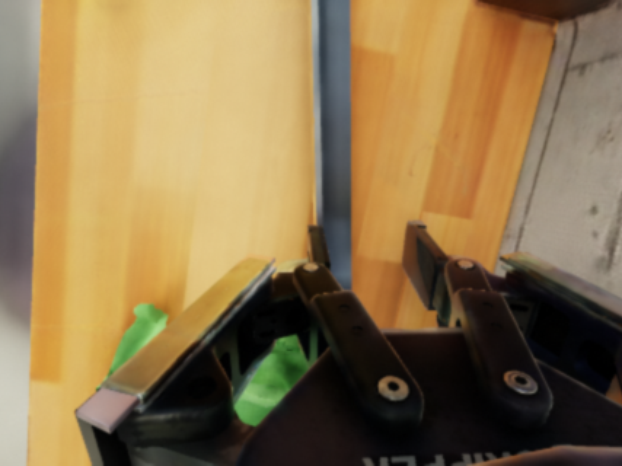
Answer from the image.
Which of the spot at pixel (5, 18) and the spot at pixel (53, 112) is the camera farther from?
=> The spot at pixel (5, 18)
what is distance of the spot at pixel (428, 401) to the camera
=> 76 millimetres
What depth would a depth sensor at the camera report for the spot at pixel (37, 297)?
=> 202 millimetres
Find which of the spot at pixel (286, 430) and the spot at pixel (300, 373) lies farther from the camera.
=> The spot at pixel (300, 373)
